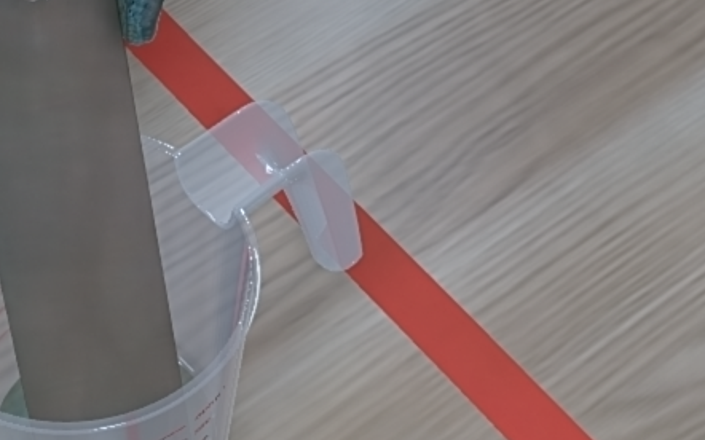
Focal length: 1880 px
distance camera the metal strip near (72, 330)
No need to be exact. About 20 inches
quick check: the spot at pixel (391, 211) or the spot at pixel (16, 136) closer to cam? The spot at pixel (16, 136)
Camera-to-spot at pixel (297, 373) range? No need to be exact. About 22 inches
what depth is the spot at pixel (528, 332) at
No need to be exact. About 23 inches
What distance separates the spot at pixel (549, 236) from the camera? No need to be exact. About 24 inches
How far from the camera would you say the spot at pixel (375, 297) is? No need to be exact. About 23 inches
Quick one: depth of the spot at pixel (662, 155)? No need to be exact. About 24 inches
